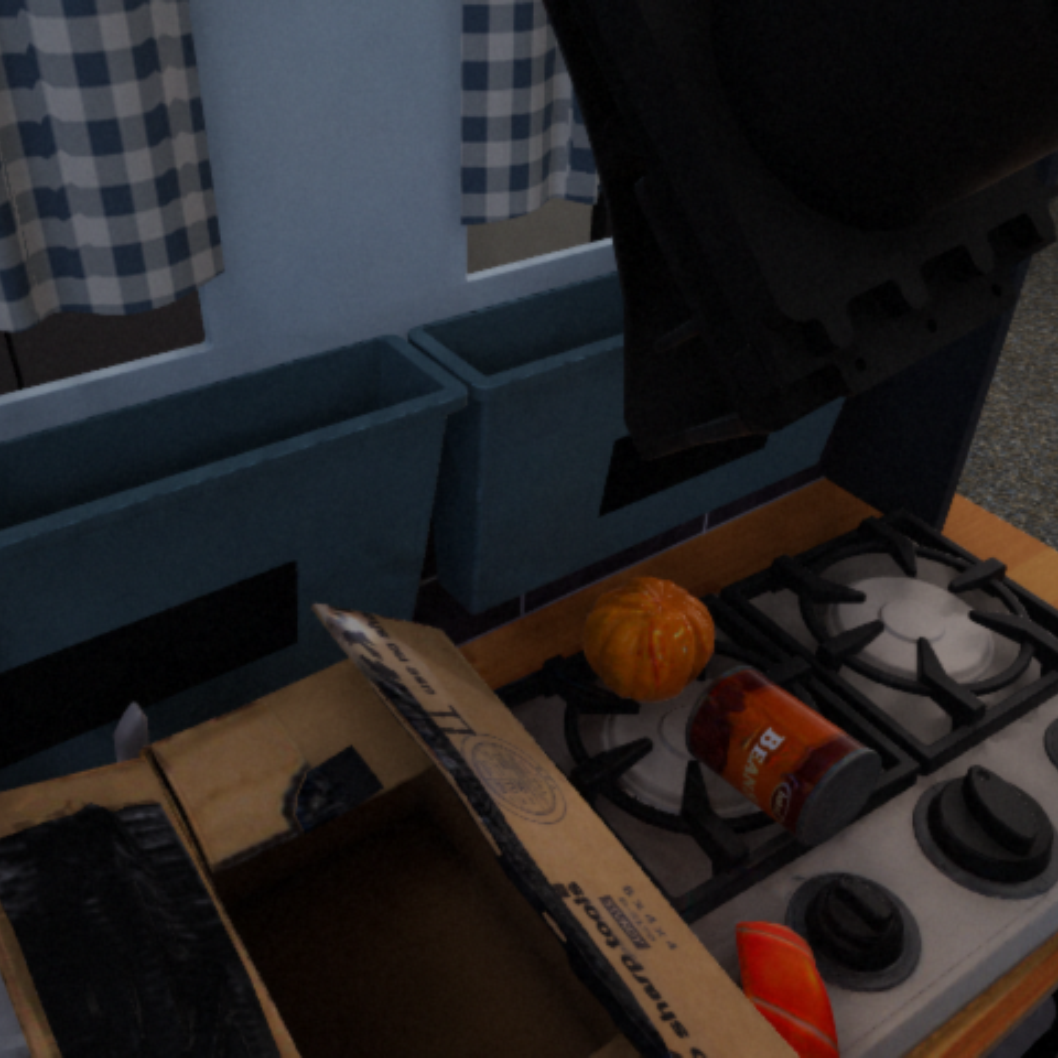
The orange toy pumpkin is roughly 5.4 cm across.
Between the orange toy pumpkin at x=655, y=635 and the stove knob at x=1003, y=823, the distance is 15.6 cm.
A gripper closing on the orange can needs an opening of about 4.3 cm.
Measured along its longest side, the orange can is about 7.6 cm.
